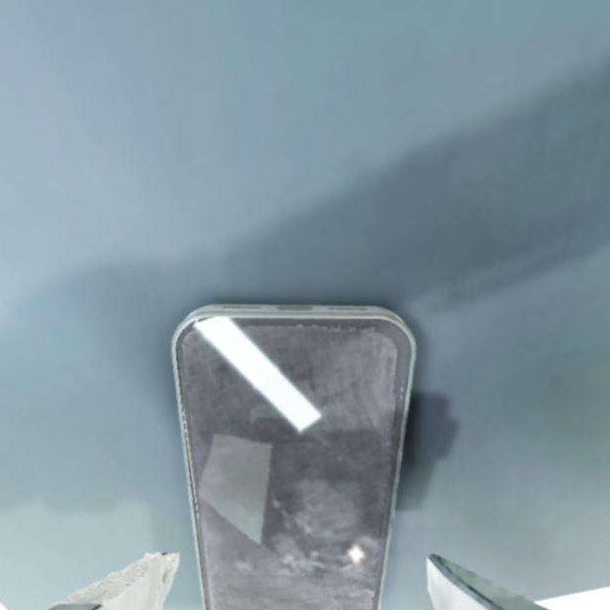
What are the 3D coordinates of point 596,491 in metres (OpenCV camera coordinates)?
(0.128, 0.082, 0.141)

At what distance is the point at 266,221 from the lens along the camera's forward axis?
102 millimetres

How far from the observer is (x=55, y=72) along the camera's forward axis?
8.8 cm

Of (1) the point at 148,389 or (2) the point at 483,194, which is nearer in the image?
(2) the point at 483,194

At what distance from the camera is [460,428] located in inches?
5.07

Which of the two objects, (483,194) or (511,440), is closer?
(483,194)

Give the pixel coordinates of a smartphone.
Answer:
(292,525)

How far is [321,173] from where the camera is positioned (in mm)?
97

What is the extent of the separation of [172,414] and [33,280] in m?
0.07

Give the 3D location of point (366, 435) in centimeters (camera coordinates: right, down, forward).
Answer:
(2.2, 4.7, 11.5)

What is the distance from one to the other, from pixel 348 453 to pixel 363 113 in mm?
113

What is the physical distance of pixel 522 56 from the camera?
89mm

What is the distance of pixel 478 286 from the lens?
0.11 meters

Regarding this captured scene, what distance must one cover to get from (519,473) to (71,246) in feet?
0.64

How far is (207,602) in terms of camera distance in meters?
0.14

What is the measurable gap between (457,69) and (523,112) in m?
0.02

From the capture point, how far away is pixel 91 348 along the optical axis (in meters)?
0.12
